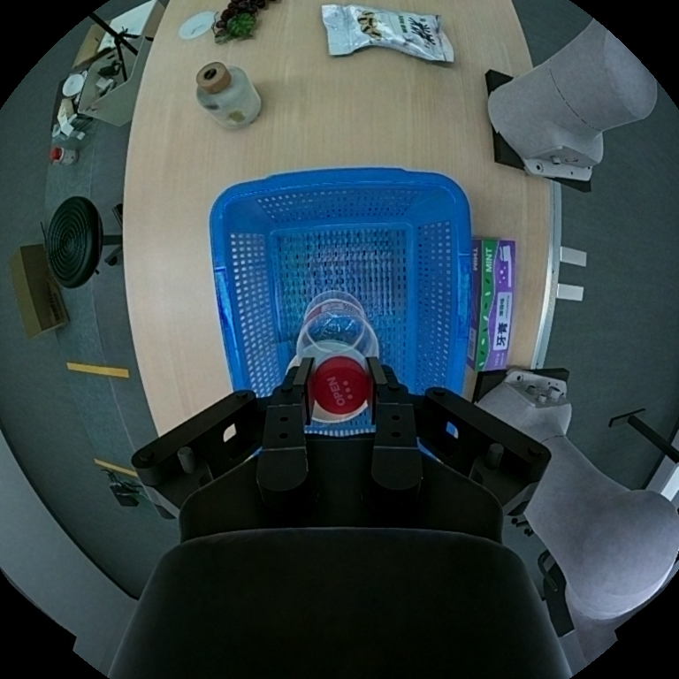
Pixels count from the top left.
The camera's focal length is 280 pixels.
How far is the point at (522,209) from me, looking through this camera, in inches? 13.4
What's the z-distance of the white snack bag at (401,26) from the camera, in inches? 8.7
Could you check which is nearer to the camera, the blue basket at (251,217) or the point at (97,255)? blue basket at (251,217)
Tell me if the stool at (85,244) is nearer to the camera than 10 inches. no
